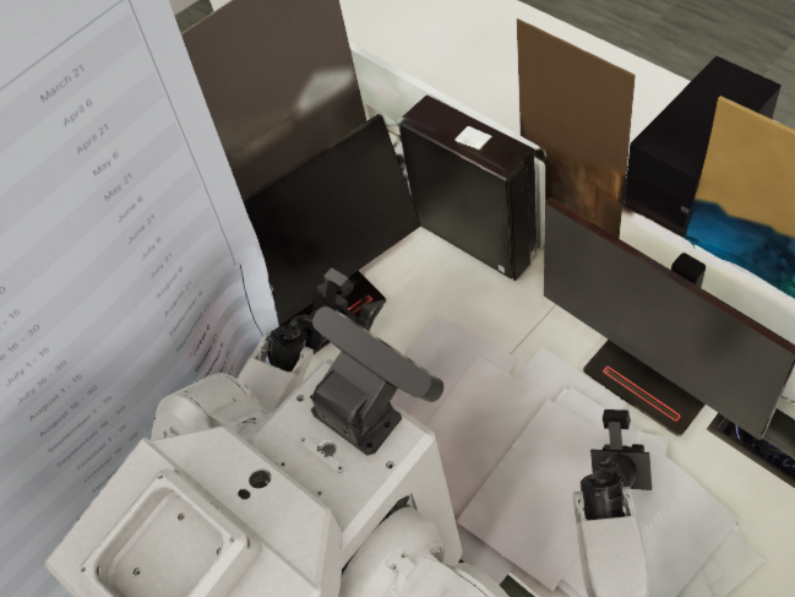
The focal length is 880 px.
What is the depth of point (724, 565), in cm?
153.1
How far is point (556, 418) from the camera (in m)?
1.71
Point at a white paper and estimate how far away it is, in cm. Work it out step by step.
Pixel: (478, 400)
Edge pixels: (442, 404), (504, 456)
Size in pixels = √((504 - 442)² + (456 - 404)²) = 81 px
True size ≈ 16.3 cm
Distance from the camera = focal length × true size / size in pixels = 880 × 16.3 / 81 = 177.1 cm
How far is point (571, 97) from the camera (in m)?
1.59
